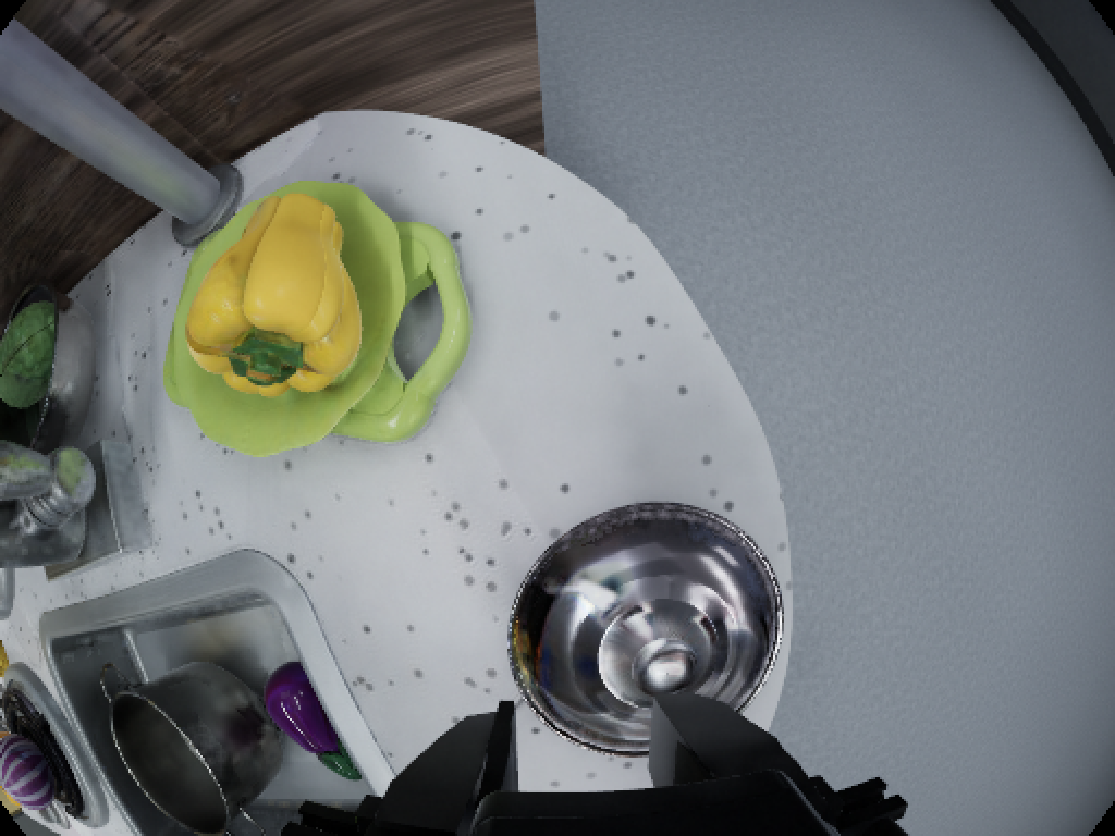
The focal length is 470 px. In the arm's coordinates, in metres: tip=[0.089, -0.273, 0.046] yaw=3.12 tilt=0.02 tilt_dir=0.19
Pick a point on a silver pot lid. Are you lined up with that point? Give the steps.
Silver pot lid: pixel (602, 630)
Where the gripper would land: (582, 679)
Gap right in the image ~ 0.006 m
Gap up in the image ~ 0.016 m
Image right, in the arm's axes = (cos(yaw), sin(yaw)) = (cos(3.12), sin(3.12)) = (-1.000, 0.022)
Image up, in the arm's axes = (-sin(yaw), cos(yaw)) = (-0.022, -1.000)
Move = gap right * image right + gap up * image up = 0.006 * (-1.000, 0.022) + 0.016 * (-0.022, -1.000) = (-0.006, -0.016) m
Target = tip + move = (0.089, -0.273) + (-0.006, -0.016) = (0.083, -0.289) m
Distance to move = sqrt((-0.006)**2 + (-0.016)**2) = 0.017 m
Lined up (within 0.02 m)? 0.017 < 0.02, so yes
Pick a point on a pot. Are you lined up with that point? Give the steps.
Pot: pixel (162, 732)
Where the gripper would land: (582, 679)
Gap right in the image ~ -0.259 m
Gap up in the image ~ -0.115 m
Image right, in the arm's axes = (cos(yaw), sin(yaw)) = (cos(3.12), sin(3.12)) = (-1.000, 0.022)
Image up, in the arm's axes = (-sin(yaw), cos(yaw)) = (-0.022, -1.000)
Move = gap right * image right + gap up * image up = -0.259 * (-1.000, 0.022) + (-0.115) * (-0.022, -1.000) = (0.262, 0.109) m
Target = tip + move = (0.089, -0.273) + (0.262, 0.109) = (0.351, -0.164) m
Distance to move = sqrt(0.262**2 + 0.109**2) = 0.284 m
Lined up (within 0.02 m)? 0.284 >= 0.02, so no
